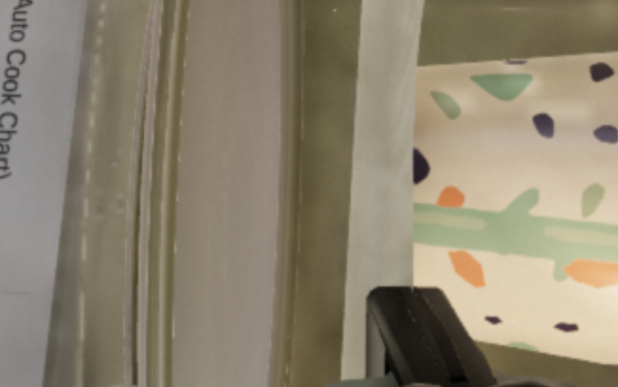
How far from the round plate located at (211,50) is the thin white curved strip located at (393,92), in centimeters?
Around 5.8 cm.
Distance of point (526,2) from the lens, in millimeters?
Around 472 mm.
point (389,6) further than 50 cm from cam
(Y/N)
N.
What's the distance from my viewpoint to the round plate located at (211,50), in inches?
Around 9.5 in.
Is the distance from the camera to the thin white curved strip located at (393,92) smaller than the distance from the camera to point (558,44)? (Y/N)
Y.
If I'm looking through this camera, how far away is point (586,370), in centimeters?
Around 44.4 cm.
